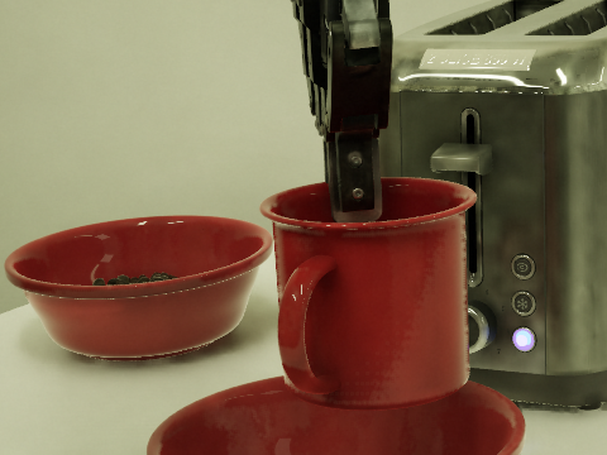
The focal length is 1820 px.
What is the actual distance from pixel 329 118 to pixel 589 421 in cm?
26.0

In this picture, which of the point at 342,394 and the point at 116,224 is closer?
the point at 342,394

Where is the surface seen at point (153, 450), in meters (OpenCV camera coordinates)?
(-0.064, 0.096, 0.780)

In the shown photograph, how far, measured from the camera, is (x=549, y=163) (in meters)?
0.916

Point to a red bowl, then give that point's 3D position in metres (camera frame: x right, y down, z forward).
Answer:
[218, 290], at (-0.050, 0.037, 1.064)

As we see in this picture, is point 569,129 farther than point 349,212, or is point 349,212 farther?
point 569,129

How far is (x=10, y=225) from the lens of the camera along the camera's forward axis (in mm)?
1408

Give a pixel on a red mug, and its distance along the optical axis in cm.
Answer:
(409,310), 74.0 cm

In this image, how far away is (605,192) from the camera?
92.2 cm

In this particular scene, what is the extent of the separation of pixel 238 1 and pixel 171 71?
0.243 feet

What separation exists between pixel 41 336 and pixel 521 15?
14.21 inches

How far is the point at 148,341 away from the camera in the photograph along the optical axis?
1063 mm

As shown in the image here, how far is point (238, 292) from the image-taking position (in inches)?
42.58

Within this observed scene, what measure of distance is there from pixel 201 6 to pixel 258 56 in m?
0.058

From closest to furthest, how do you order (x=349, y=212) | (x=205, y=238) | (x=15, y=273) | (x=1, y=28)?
(x=349, y=212) → (x=15, y=273) → (x=205, y=238) → (x=1, y=28)

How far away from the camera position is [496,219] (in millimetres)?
935

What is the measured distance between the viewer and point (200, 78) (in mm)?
1399

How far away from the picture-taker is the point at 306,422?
857 mm

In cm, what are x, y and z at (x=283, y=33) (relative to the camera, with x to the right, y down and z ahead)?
(-1.5, -14.9, 139.8)
